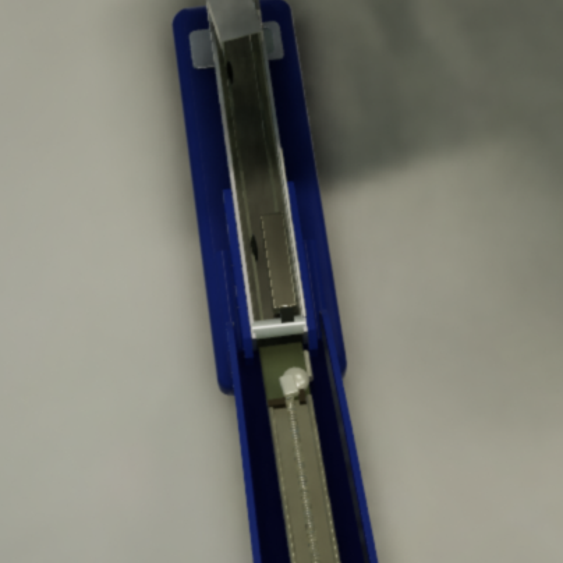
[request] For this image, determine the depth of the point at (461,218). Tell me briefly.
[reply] About 554 mm.
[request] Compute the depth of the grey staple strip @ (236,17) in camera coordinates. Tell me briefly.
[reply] It's roughly 537 mm from the lens.
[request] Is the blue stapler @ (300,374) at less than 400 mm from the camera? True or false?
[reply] false
